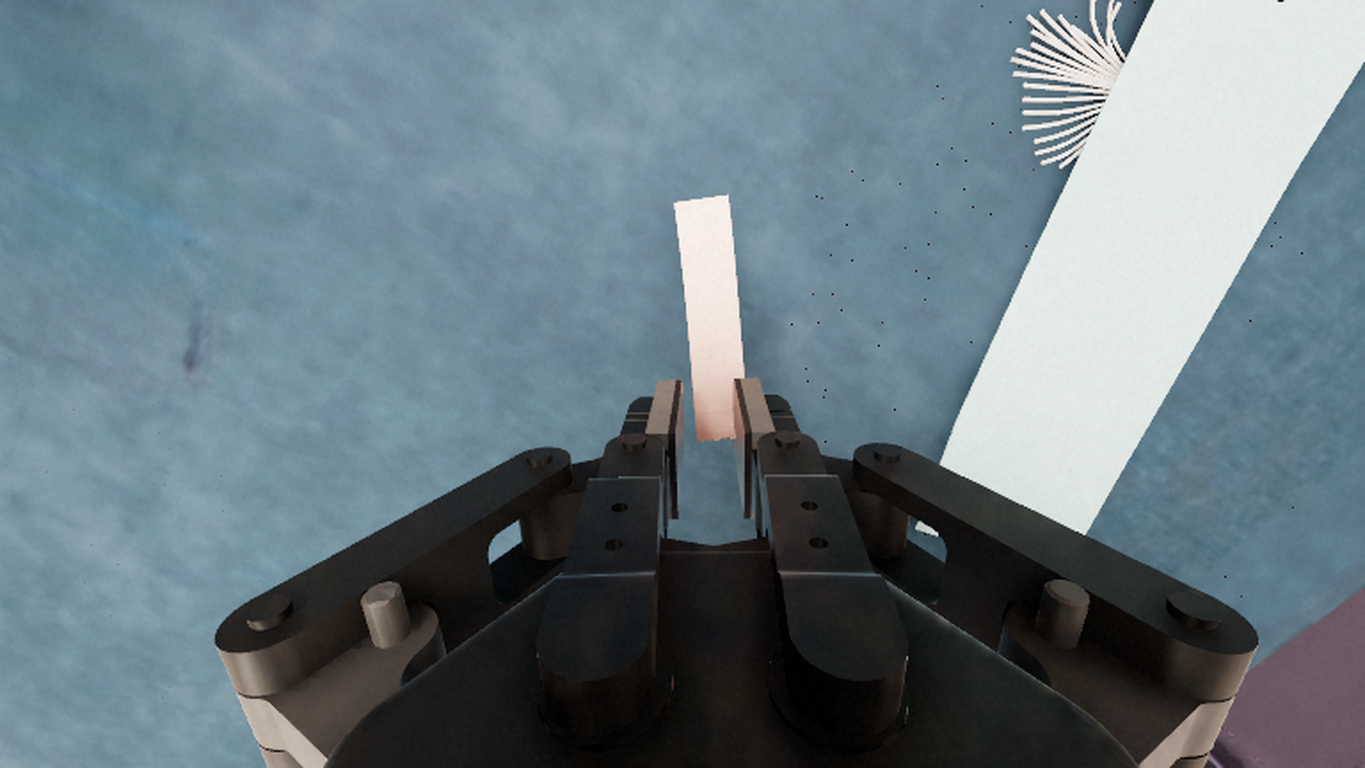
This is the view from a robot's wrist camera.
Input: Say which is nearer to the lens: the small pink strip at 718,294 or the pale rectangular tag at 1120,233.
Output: the small pink strip
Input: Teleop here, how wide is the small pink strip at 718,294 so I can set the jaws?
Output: 1.5 cm
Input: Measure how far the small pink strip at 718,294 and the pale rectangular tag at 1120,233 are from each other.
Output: 14.6 cm
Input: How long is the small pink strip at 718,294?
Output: 6.6 cm
